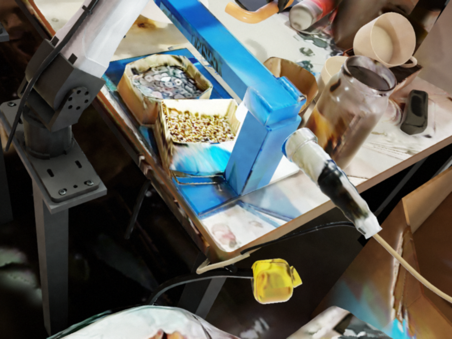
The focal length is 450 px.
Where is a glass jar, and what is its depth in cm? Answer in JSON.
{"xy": [356, 90], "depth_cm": 67.4}
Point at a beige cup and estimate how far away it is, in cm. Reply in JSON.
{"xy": [393, 42], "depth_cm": 100.5}
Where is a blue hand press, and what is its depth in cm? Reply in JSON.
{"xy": [272, 101], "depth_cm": 57.9}
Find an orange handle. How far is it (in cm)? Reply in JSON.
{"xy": [265, 12], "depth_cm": 82.6}
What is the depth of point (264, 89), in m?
0.592
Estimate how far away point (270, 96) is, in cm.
58.6
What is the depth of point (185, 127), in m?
0.718
